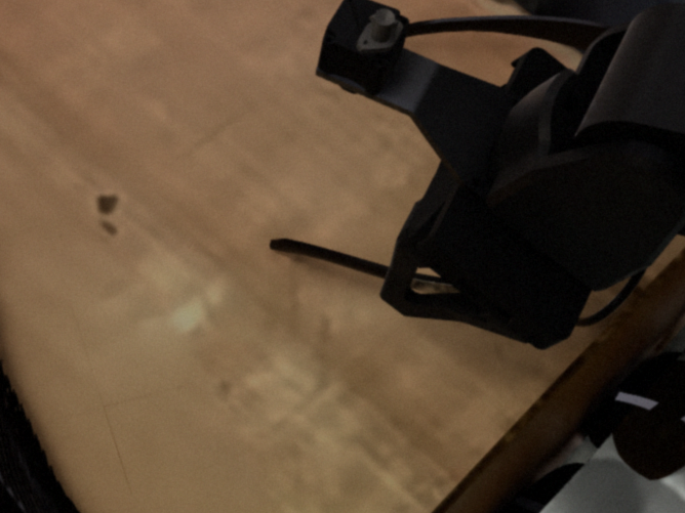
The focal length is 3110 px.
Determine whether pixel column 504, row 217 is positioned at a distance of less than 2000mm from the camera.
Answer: yep
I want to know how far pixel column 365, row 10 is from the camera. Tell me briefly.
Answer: It's roughly 1131mm from the lens.
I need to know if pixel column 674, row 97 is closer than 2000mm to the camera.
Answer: yep
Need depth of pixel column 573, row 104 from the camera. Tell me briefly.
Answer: 1117mm, roughly.
